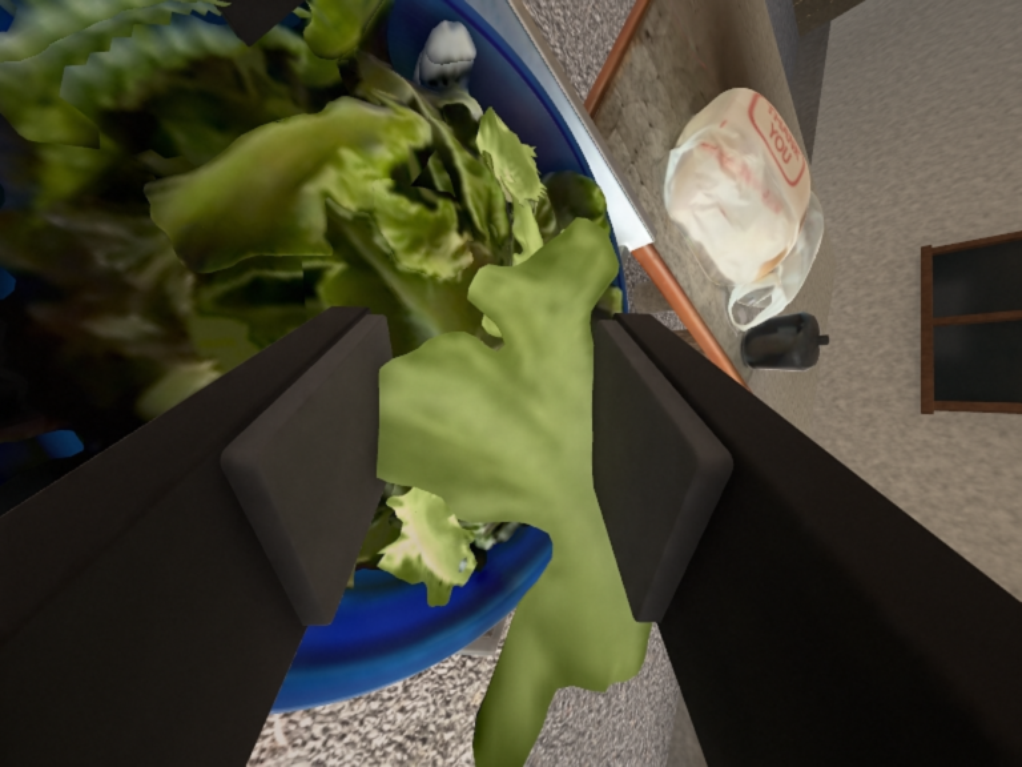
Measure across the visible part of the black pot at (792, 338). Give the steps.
Real size ≈ 12.9 cm
Edges: (787, 314), (787, 369)
Size in pixels = 369 - 314 = 55 px
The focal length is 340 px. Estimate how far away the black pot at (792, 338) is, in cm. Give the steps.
Depth = focal length · real size / size in pixels = 340 · 12.9 / 55 = 79.7 cm
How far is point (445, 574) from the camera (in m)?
0.170
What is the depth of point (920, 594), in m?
0.019
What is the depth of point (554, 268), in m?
0.062
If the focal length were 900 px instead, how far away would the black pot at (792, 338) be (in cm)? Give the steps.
Depth = focal length · real size / size in pixels = 900 · 12.9 / 55 = 211.1 cm
